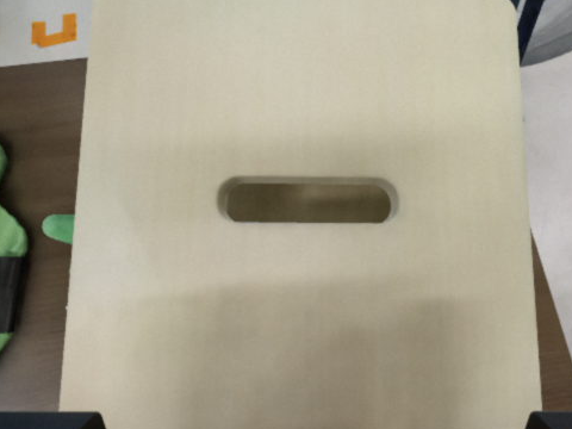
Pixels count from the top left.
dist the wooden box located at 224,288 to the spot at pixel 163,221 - 3 centimeters.
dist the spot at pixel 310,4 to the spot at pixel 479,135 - 7 centimeters.
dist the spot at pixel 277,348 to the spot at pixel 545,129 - 134 centimeters.
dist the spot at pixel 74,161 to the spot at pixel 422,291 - 26 centimeters.
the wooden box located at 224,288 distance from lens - 9 centimeters.
